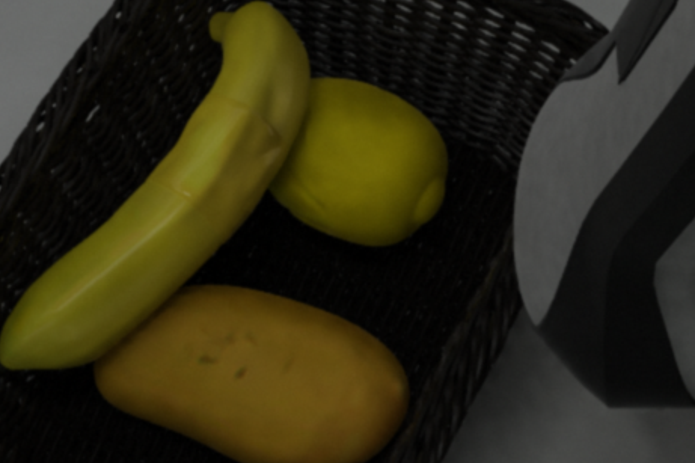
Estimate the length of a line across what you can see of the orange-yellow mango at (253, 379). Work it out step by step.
Physical size ≈ 6.2 cm
Edge pixels: (221, 453), (289, 298)
Size in the image = √((289 − 221)² + (453 − 298)²) = 169 px
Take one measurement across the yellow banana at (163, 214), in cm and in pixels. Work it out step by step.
Physical size ≈ 15.9 cm
Edge pixels: (58, 369), (292, 26)
Size in the image = √((292 − 58)² + (369 − 26)²) = 415 px
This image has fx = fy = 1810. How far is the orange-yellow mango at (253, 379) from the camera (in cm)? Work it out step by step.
Depth = focal length × physical size ÷ size in the image = 1810 × 6.2 ÷ 169 = 66.4 cm
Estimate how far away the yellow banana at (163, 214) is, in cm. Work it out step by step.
Depth = focal length × physical size ÷ size in the image = 1810 × 15.9 ÷ 415 = 69.3 cm
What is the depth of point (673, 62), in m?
0.357
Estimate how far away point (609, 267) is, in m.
0.418
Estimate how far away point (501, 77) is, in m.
0.742
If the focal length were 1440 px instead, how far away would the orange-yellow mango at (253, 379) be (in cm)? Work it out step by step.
Depth = focal length × physical size ÷ size in the image = 1440 × 6.2 ÷ 169 = 52.8 cm
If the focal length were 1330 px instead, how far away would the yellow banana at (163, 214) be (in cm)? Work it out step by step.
Depth = focal length × physical size ÷ size in the image = 1330 × 15.9 ÷ 415 = 51.0 cm
